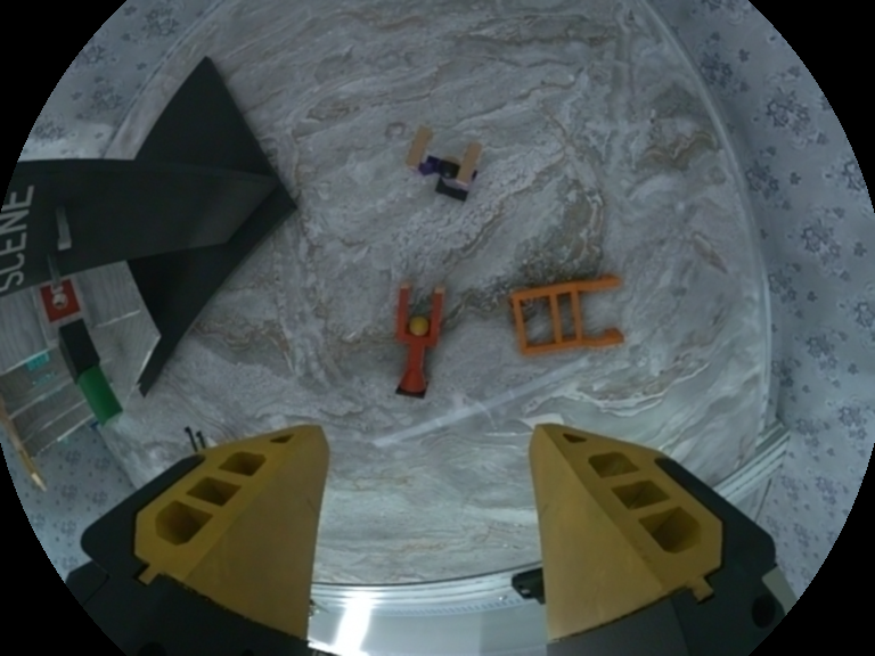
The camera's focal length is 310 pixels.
What's the left-right and up-down distance between where the gripper is pointing and the purple figurine located at (460, 175)?
A) 1.2 cm to the right and 6.7 cm up B) 1.2 cm to the right and 6.7 cm down

A)

What distance separates the figurine located at (414, 371) from the camera?
A) 31.7 cm B) 20.4 cm

B)

pointing at the surface at (301, 23): required horizontal and vertical move
A) 10.5 cm to the left and 21.0 cm up B) 10.5 cm to the right and 21.0 cm down C) 10.5 cm to the right and 21.0 cm up D) 10.5 cm to the left and 21.0 cm down

A)

Q: how far are the fingertips from the surface at (473, 453)?
A) 5.1 cm B) 9.3 cm C) 17.0 cm

C)

Whether the figurine located at (414, 371) is to the gripper's right.
A) No B) Yes

A)

